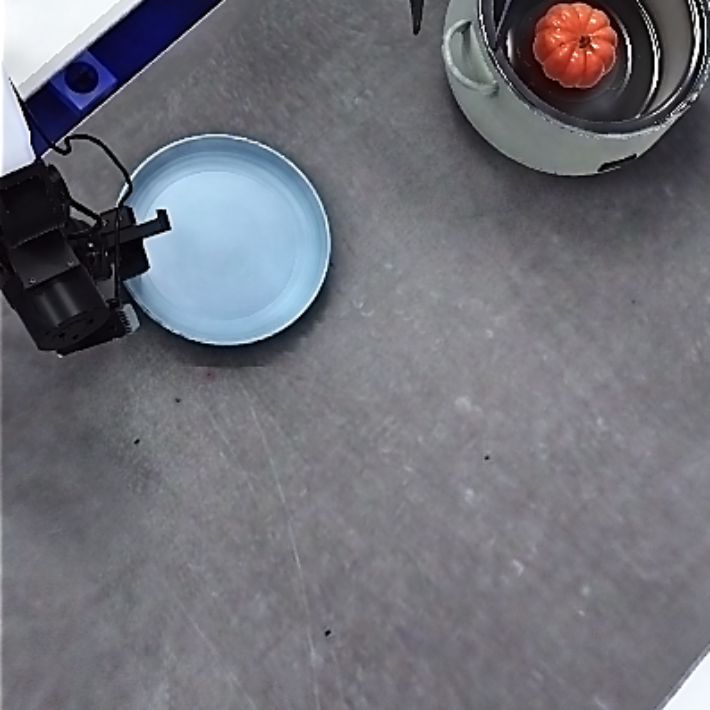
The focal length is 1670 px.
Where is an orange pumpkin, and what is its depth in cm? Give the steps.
Position in the image: (591, 42)
Edge pixels: (532, 45), (617, 45)
Size in pixels = 617 − 532 = 85 px
Physical size ≈ 8.1 cm
Distance from the camera = focal length × physical size / size in pixels = 1670 × 8.1 / 85 = 159.1 cm
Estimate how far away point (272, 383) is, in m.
1.53
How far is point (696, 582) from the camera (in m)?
1.64
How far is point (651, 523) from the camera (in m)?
1.63
